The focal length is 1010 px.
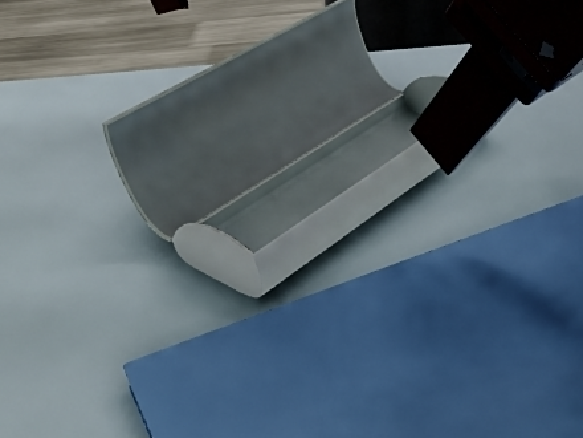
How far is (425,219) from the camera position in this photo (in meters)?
0.42

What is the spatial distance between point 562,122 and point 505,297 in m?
0.15

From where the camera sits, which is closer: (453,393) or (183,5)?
(453,393)

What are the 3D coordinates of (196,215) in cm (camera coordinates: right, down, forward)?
(-4.0, -0.1, 42.7)

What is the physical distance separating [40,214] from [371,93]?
168 mm

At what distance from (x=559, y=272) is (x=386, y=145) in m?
0.13

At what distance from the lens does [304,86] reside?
1.565 ft

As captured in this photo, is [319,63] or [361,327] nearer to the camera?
[361,327]

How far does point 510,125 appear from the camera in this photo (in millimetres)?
477

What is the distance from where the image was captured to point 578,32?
0.26m

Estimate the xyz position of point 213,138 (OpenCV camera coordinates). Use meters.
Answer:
(-0.034, -0.035, 0.446)

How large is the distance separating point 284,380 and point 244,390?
1.4 centimetres

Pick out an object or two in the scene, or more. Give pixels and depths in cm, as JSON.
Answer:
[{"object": "blue notebook", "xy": [480, 402], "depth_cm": 31.4}, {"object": "glasses case", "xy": [313, 118], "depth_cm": 47.6}]

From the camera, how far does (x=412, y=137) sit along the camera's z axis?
1.559ft

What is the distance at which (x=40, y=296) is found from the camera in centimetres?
41.3

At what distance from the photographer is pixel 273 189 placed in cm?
44.6

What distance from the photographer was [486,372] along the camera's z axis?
0.32m
